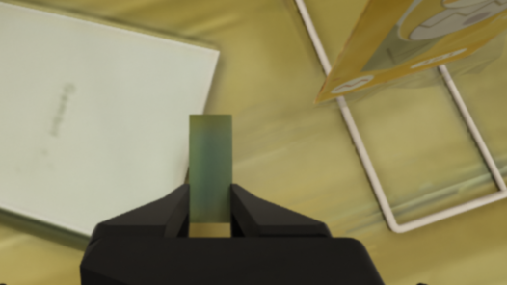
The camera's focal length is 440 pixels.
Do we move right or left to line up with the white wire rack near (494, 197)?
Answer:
Right
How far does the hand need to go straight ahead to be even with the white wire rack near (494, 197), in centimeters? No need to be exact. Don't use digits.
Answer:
Five centimetres
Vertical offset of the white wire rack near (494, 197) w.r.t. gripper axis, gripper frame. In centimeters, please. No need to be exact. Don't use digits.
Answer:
Three centimetres down
